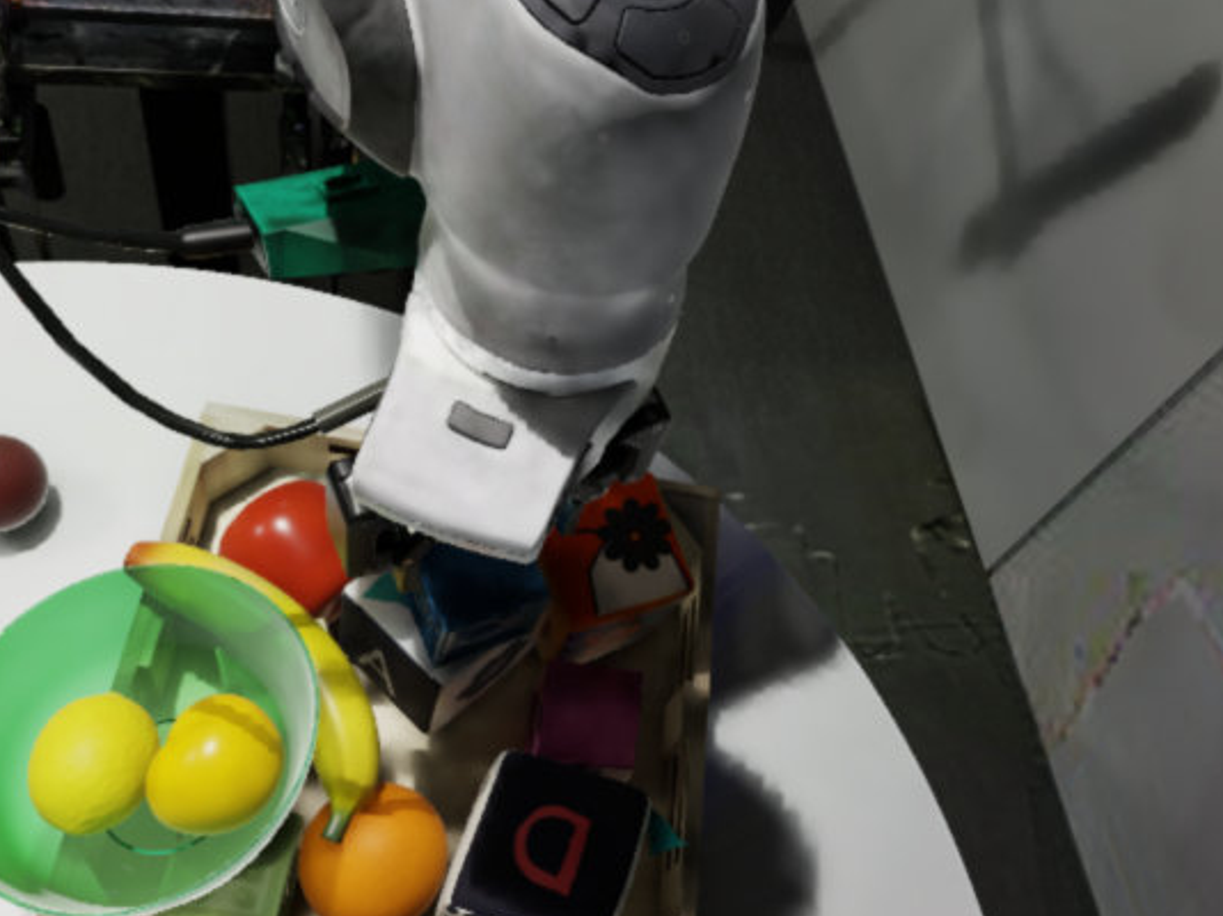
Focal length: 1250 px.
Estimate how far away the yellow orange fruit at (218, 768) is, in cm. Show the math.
Real span ≈ 5.2 cm
Edge pixels: (167, 739), (270, 799)
Span in the image = √((270 - 167)² + (799 - 739)²) = 119 px
Distance from the camera = focal length × real span / span in the image = 1250 × 5.2 / 119 = 54.6 cm
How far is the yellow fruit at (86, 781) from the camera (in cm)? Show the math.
Real span ≈ 6.3 cm
Edge pixels: (71, 833), (113, 691)
Span in the image = √((113 - 71)² + (833 - 691)²) = 148 px
Distance from the camera = focal length × real span / span in the image = 1250 × 6.3 / 148 = 53.2 cm
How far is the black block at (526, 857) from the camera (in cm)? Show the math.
Real span ≈ 8.3 cm
Edge pixels: (460, 836), (627, 891)
Span in the image = √((627 - 460)² + (891 - 836)²) = 176 px
Distance from the camera = focal length × real span / span in the image = 1250 × 8.3 / 176 = 58.9 cm
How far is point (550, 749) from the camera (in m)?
0.647
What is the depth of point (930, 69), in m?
1.760
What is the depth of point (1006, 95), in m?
1.583
